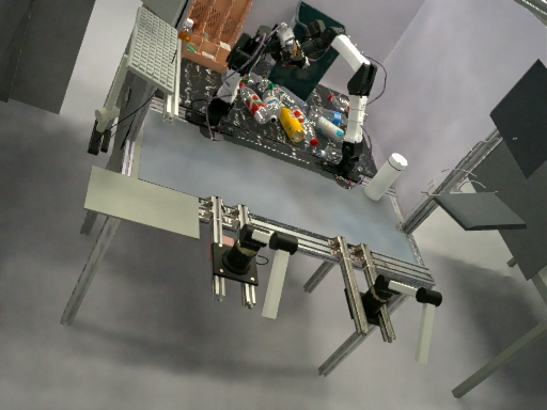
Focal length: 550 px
Which one's nearer, the yellow plastic bottle at pixel (294, 124) or the surface at (381, 321)?
the surface at (381, 321)
how much further is the white vacuum flask at pixel (373, 192) than the surface at (147, 209) from the cam
2.2 ft
Which is the more distant of the surface at (121, 78) and the surface at (153, 133)?
the surface at (153, 133)
Of the surface at (415, 73) and the surface at (344, 199), which one is farther from the camera?
the surface at (415, 73)
